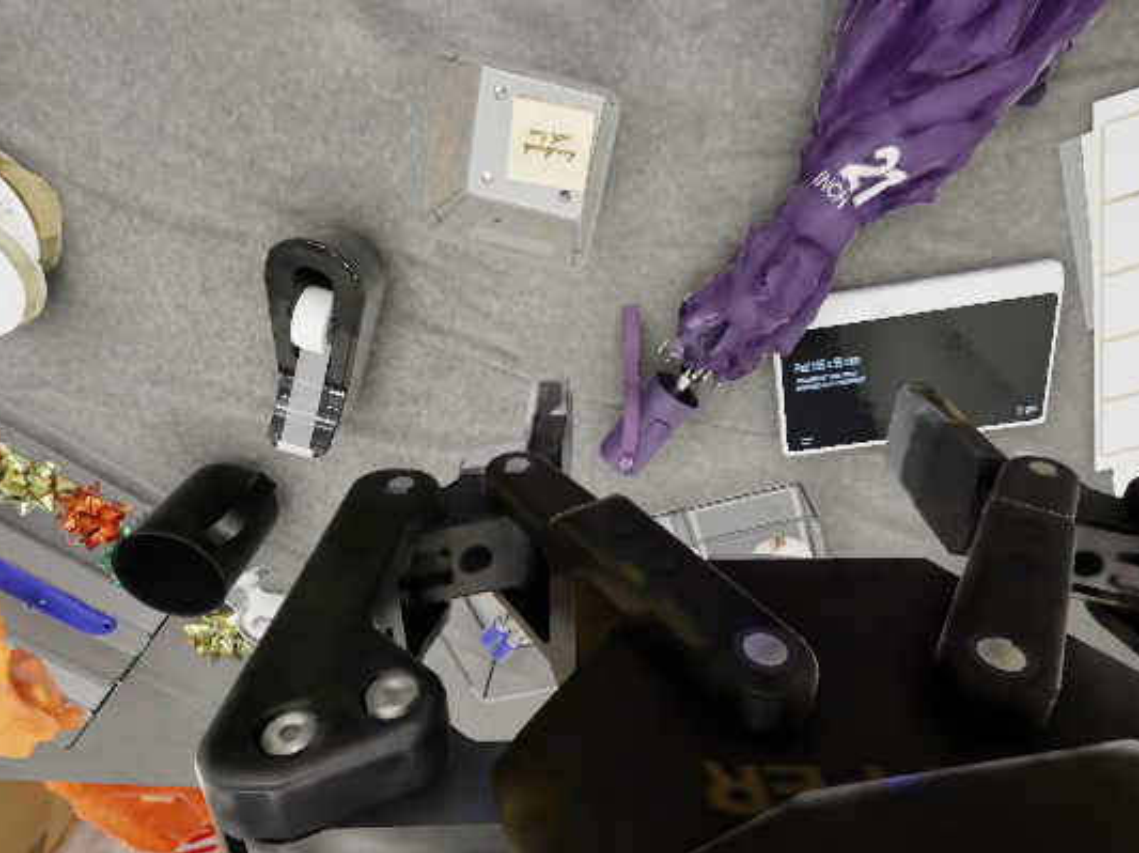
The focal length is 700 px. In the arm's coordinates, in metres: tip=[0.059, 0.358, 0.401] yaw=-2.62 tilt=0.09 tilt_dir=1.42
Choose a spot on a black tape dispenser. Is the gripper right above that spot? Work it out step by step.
Black tape dispenser: pixel (325, 390)
Where the gripper would land: (677, 167)
Error right in the image ≈ -0.239 m
Error up in the image ≈ -0.151 m
Image right, in the arm's axes = (cos(yaw), sin(yaw)) = (cos(-2.62), sin(-2.62)) = (-0.867, -0.498)
Image up, in the arm's axes = (-sin(yaw), cos(yaw)) = (0.498, -0.867)
Move = error right × image right + error up × image up = -0.239 × (-0.867, -0.498) + (-0.151) × (0.498, -0.867) = (0.132, 0.250) m
New position = tip + move = (0.059, 0.358) + (0.132, 0.250) = (0.191, 0.608) m
Distance to move = √(0.132² + 0.250²) = 0.283 m
Lined up (within 0.02 m)? 0.283 ≥ 0.02, so no
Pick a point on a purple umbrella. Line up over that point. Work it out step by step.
Purple umbrella: pixel (875, 125)
Where the gripper would land: (677, 167)
Error right in the image ≈ 0.100 m
Error up in the image ≈ 0.037 m
Image right, in the arm's axes = (cos(yaw), sin(yaw)) = (cos(-2.62), sin(-2.62)) = (-0.867, -0.498)
Image up, in the arm's axes = (-sin(yaw), cos(yaw)) = (0.498, -0.867)
Move = error right × image right + error up × image up = 0.100 × (-0.867, -0.498) + 0.037 × (0.498, -0.867) = (-0.068, -0.082) m
New position = tip + move = (0.059, 0.358) + (-0.068, -0.082) = (-0.009, 0.276) m
Distance to move = √((-0.068)² + (-0.082)²) = 0.107 m
Lined up already (within 0.02 m)? 0.107 ≥ 0.02, so no
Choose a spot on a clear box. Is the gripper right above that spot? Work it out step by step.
Clear box: pixel (462, 135)
Where the gripper would land: (677, 167)
Error right in the image ≈ -0.133 m
Error up in the image ≈ 0.018 m
Image right, in the arm's axes = (cos(yaw), sin(yaw)) = (cos(-2.62), sin(-2.62)) = (-0.867, -0.498)
Image up, in the arm's axes = (-sin(yaw), cos(yaw)) = (0.498, -0.867)
Move = error right × image right + error up × image up = -0.133 × (-0.867, -0.498) + 0.018 × (0.498, -0.867) = (0.124, 0.051) m
New position = tip + move = (0.059, 0.358) + (0.124, 0.051) = (0.183, 0.409) m
Distance to move = √(0.124² + 0.051²) = 0.134 m
Lined up (within 0.02 m)? 0.134 ≥ 0.02, so no
